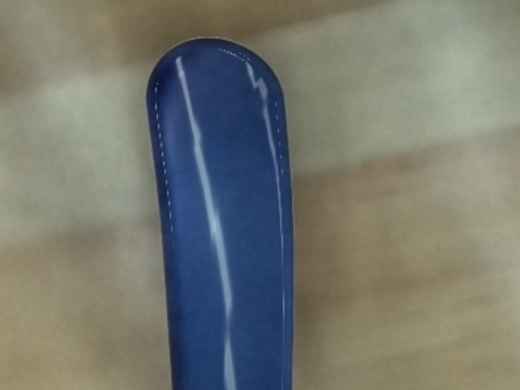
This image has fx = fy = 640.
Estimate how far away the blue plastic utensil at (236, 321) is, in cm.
8.6
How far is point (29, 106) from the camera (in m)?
0.114
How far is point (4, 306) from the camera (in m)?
0.119
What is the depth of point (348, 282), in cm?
11.9
